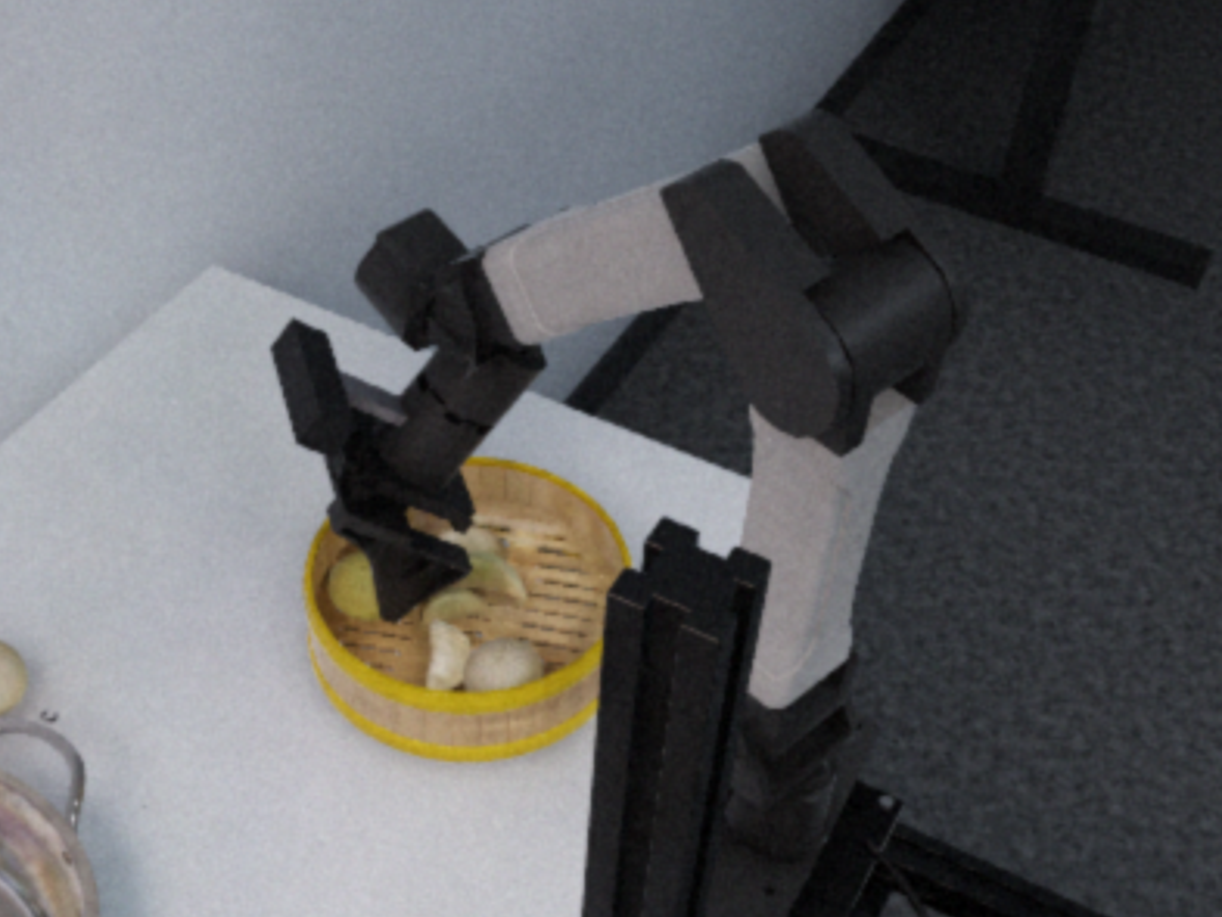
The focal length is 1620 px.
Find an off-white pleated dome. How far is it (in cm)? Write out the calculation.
Position in the image: (523, 660)
Opposite edges: (463, 668), (540, 658)
Apparent span = √((540 - 463)² + (668 - 658)²) = 78 px
Real span ≈ 4.9 cm
Distance from the camera = focal length × real span / apparent span = 1620 × 4.9 / 78 = 101.8 cm
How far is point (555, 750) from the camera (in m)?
1.057
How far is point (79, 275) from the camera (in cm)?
124.0
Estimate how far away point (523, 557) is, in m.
1.133
